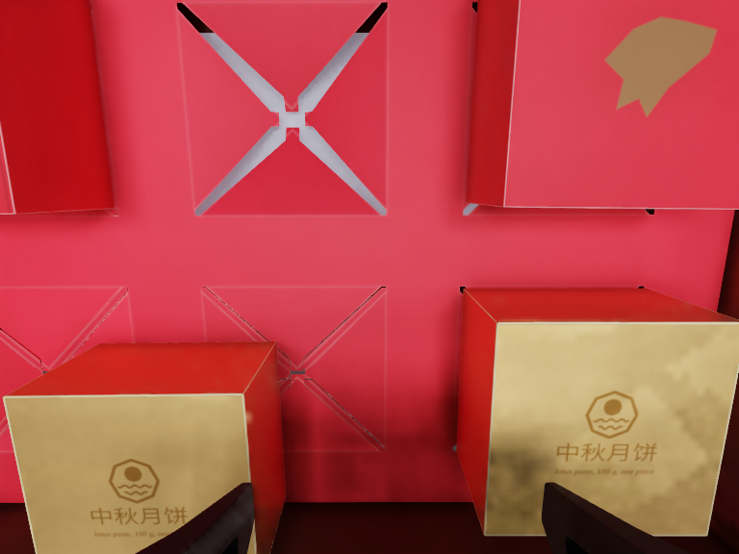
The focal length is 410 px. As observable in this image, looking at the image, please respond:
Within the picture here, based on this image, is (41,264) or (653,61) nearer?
(653,61)

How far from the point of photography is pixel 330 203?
0.566 ft

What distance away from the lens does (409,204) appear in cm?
17.1

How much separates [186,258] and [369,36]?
11.9 cm

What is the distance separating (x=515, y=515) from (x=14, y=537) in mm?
218

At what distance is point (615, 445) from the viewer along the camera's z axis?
0.452 feet

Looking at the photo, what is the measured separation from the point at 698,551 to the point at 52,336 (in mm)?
299

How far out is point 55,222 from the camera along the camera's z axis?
17.2 cm

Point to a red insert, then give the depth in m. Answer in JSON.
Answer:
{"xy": [401, 91], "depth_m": 0.162}

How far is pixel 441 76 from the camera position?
0.16 metres

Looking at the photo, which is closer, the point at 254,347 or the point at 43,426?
the point at 43,426

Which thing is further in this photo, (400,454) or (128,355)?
(400,454)

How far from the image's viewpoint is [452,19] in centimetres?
15.7

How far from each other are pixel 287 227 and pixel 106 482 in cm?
11.3

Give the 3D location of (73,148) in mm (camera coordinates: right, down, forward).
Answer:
(-107, -46, 147)

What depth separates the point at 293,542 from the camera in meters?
0.18

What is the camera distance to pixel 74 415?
0.445 ft

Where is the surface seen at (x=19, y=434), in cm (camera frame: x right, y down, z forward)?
(-11.8, 5.3, 13.7)

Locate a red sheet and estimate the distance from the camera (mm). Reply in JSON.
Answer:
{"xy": [322, 348], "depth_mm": 183}
